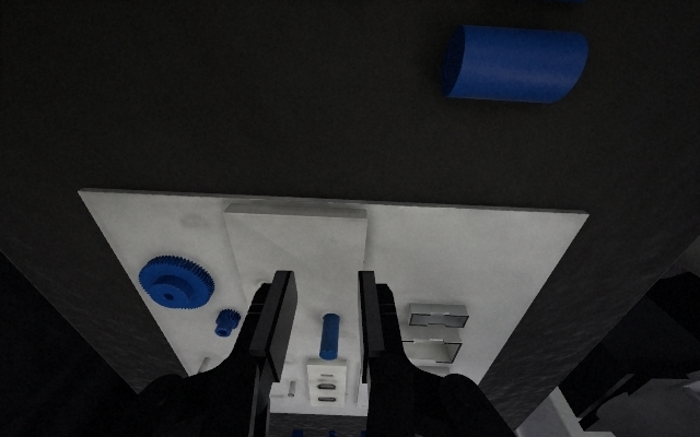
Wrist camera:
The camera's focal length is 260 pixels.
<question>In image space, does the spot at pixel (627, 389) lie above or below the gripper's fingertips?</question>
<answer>The spot at pixel (627, 389) appears below the gripper's fingertips in the picture.</answer>
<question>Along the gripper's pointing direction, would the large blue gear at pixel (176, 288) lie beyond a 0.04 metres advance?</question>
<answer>yes</answer>
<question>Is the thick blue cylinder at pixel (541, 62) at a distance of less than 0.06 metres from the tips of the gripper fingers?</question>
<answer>no</answer>
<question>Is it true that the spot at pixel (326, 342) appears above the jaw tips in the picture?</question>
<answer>No.</answer>
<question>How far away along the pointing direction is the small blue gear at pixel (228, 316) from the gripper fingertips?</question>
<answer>It's 0.09 metres.</answer>
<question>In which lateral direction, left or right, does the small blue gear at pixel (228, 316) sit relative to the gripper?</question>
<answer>Confirmed: left.</answer>
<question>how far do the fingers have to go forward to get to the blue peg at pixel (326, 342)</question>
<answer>Estimated 0.05 metres.</answer>
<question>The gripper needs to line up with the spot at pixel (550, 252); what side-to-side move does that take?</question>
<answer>0.18 metres right or so.</answer>
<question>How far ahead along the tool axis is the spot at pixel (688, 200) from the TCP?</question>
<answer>Estimated 0.09 metres.</answer>
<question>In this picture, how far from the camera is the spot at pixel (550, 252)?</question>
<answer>I'd estimate 0.22 metres.</answer>
